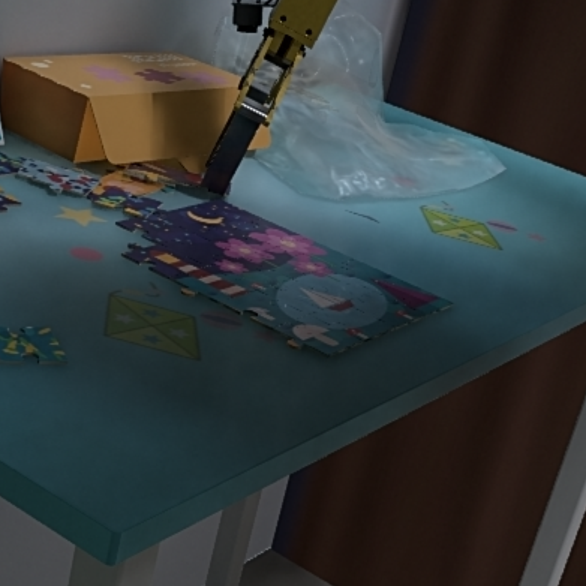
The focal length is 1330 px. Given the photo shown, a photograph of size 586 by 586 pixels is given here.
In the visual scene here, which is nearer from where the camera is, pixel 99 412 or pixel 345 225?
pixel 99 412

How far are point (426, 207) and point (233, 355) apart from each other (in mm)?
446

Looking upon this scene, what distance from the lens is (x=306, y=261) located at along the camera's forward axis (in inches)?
40.52

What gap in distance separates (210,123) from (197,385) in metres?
0.472

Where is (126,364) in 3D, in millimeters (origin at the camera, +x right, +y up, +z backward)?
(-100, -43, -799)

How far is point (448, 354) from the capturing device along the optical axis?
0.927 metres

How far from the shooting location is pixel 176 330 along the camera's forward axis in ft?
2.827

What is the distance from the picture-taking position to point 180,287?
932mm

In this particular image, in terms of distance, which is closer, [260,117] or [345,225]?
[260,117]

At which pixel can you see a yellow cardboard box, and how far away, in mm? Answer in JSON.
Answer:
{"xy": [155, 87], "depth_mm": 1187}

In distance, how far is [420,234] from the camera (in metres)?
1.164

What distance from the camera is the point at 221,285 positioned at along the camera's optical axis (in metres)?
0.944

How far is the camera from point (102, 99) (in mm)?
1121

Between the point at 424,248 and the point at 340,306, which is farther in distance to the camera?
the point at 424,248

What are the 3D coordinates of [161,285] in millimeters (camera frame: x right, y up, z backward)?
(-92, 5, -927)

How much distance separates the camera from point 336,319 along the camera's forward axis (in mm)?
933

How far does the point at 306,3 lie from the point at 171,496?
1.700 ft

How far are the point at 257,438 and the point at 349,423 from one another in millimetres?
75
